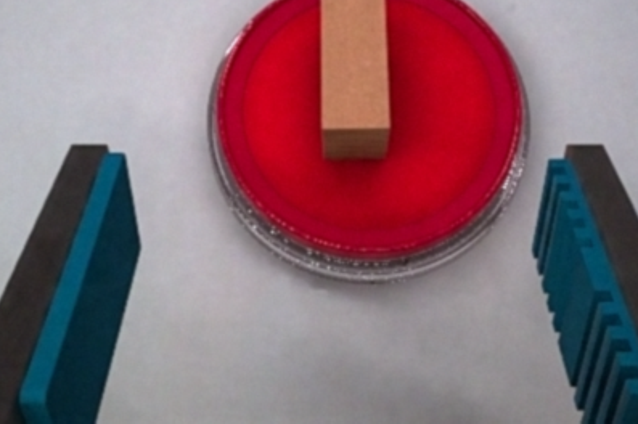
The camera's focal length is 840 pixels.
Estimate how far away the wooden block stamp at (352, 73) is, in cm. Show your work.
Actual span ≈ 1.5 cm
Endpoints: (321, 73), (388, 73)
Apparent span = 388 - 321 = 67 px
Distance from the camera = focal length * actual span / apparent span = 840 * 1.5 / 67 = 18.8 cm
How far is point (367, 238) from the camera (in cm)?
19.5
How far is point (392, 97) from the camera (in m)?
0.207
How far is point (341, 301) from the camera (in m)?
0.203
